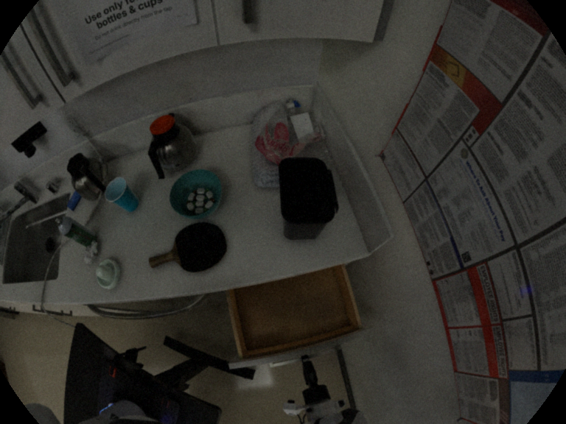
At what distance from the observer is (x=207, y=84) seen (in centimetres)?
65.7

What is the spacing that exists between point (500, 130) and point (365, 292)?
0.677m

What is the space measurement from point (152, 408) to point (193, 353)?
0.779 m

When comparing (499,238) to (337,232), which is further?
(337,232)

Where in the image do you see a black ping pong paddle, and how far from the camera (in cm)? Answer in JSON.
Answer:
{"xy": [197, 245], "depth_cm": 62.3}

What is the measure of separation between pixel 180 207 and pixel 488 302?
80.5 centimetres

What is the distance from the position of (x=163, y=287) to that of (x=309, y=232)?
46.0 centimetres

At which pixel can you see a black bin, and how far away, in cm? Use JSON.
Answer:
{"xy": [304, 211], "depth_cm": 68.9}

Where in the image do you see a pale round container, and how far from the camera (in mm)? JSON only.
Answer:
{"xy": [105, 267], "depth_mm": 541}

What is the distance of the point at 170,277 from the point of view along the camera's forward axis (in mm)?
587

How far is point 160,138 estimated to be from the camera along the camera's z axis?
2.021 ft

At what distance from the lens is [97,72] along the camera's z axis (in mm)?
248

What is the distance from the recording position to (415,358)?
0.427m

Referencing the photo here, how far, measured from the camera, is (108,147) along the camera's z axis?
2.354 feet

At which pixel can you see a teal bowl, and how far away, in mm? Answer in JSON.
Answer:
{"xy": [202, 178], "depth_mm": 704}

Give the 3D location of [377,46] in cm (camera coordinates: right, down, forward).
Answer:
(20.8, -36.4, 36.2)

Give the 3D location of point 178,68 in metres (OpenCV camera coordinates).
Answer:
(-0.340, -0.468, 0.567)

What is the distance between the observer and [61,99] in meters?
0.245

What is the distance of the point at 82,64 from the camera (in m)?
0.218

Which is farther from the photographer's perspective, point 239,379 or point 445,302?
point 239,379

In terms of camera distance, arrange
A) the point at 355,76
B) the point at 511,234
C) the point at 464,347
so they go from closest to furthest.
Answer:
the point at 511,234 < the point at 464,347 < the point at 355,76

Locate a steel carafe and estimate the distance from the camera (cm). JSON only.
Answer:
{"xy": [87, 174], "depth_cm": 56.7}
